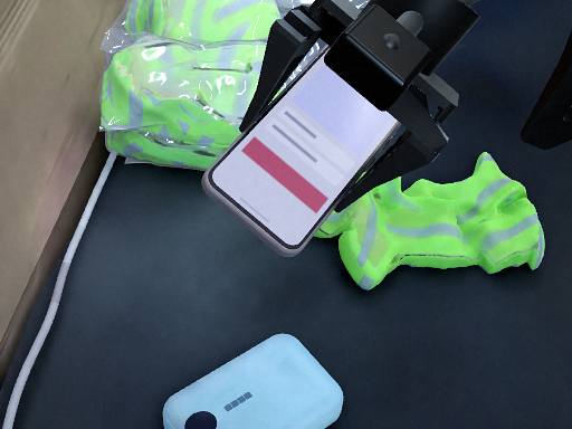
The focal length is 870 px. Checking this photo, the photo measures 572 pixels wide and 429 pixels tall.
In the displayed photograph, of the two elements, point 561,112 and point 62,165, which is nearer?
point 561,112

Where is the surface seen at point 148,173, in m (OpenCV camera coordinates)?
(-0.118, -0.035, 0.741)

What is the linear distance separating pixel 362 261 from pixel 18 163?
0.870 ft

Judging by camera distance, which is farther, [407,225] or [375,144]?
[407,225]

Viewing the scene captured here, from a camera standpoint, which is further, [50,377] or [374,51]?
[50,377]

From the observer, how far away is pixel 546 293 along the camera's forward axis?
0.68 metres

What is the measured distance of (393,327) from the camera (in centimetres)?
65.0

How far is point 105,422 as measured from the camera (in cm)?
58.3

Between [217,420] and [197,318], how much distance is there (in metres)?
0.10

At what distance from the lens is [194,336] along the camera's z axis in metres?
0.63

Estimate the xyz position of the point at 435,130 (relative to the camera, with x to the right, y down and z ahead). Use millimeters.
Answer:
(86, -48, 499)

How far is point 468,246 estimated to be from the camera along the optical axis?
2.273ft

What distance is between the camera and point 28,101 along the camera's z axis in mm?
645

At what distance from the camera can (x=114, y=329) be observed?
634 mm

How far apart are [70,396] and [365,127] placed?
0.27 metres

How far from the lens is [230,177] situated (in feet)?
1.74

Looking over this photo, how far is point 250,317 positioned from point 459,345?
0.512 ft
